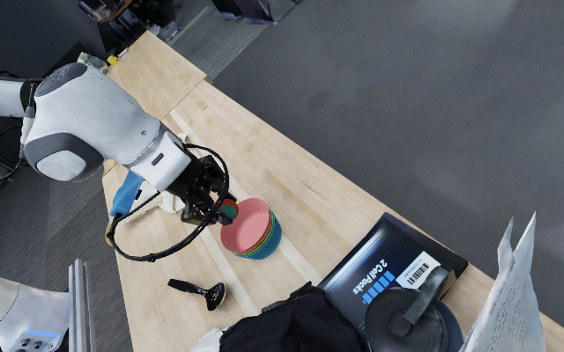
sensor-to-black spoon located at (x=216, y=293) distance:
0.67m
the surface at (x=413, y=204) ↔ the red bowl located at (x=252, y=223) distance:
1.18m
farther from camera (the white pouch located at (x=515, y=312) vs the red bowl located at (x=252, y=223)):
the red bowl
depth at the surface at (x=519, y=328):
0.24m
